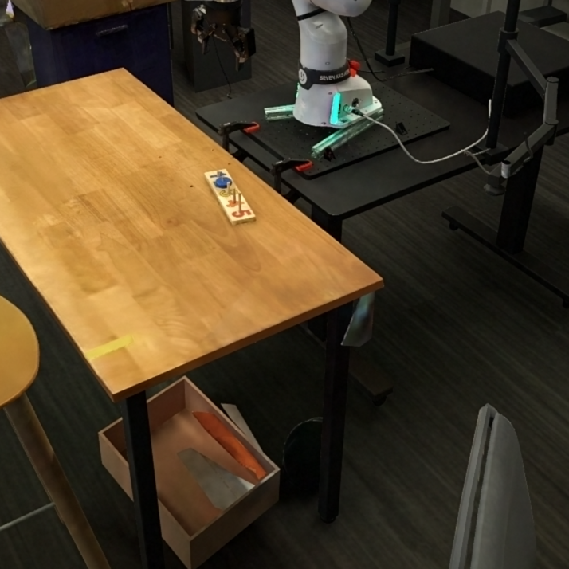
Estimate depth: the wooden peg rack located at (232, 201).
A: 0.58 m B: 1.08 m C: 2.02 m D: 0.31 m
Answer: C
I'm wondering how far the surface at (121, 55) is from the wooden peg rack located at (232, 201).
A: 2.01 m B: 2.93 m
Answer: A
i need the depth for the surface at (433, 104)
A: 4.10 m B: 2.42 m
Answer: B
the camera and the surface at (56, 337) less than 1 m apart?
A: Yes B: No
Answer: B
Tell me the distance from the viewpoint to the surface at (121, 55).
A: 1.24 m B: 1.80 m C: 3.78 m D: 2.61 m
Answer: C
